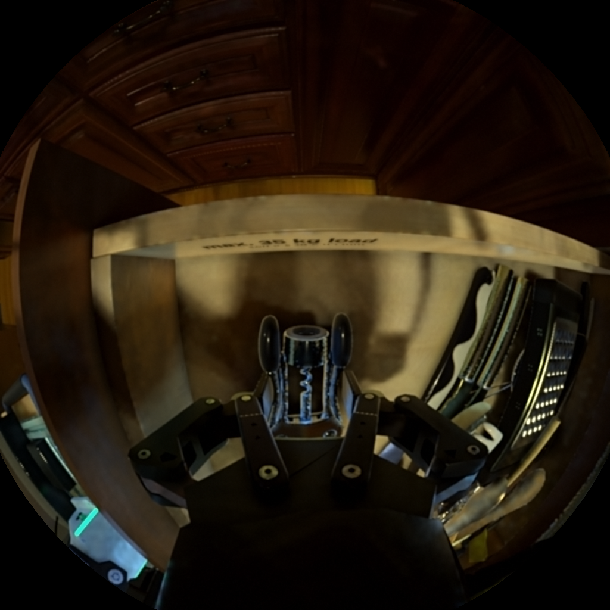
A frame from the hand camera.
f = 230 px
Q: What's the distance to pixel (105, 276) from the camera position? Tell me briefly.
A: Roughly 8.6 cm.
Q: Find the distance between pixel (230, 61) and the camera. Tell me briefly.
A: Pixel (230, 61) sits about 22.2 cm away.
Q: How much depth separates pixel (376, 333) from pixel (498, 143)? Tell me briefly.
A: 3.0 cm, approximately.
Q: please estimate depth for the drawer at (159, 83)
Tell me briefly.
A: It's roughly 22.6 cm from the lens.
